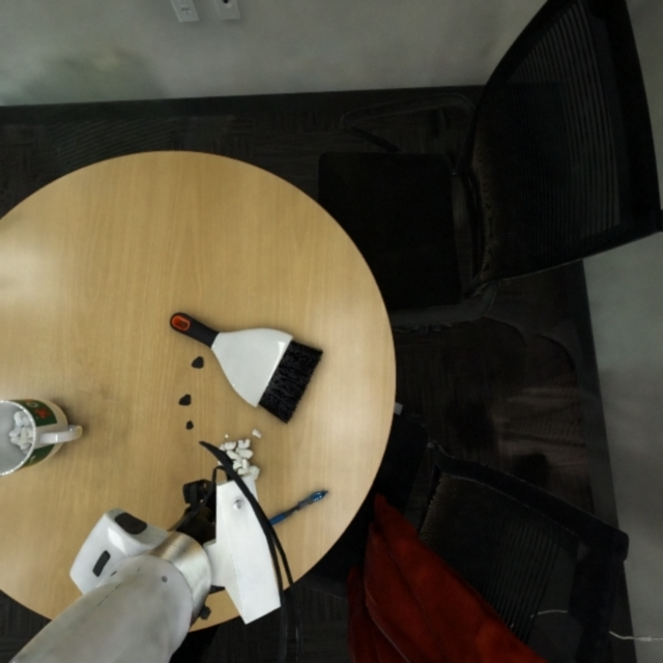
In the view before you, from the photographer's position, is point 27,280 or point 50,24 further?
point 50,24

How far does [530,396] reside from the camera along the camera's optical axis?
1.327 metres

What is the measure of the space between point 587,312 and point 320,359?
1199 mm

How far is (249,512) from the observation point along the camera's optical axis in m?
0.343

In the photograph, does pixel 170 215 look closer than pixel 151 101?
Yes

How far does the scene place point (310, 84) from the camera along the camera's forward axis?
1.357m

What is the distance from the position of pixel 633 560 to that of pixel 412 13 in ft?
6.519

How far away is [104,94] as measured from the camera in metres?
1.373

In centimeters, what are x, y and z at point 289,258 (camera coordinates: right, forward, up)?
(-8.4, 65.5, 14.6)

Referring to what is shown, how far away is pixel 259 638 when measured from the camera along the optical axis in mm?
1227

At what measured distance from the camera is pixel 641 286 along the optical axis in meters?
1.045

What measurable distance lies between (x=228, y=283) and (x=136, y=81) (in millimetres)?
1266

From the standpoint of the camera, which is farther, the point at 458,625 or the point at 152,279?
the point at 152,279

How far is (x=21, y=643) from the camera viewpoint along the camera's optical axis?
4.049 feet

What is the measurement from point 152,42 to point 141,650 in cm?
164.2

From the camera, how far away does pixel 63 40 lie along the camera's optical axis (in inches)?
45.31

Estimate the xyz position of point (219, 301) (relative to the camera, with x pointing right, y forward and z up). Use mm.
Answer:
(-221, 645, 58)
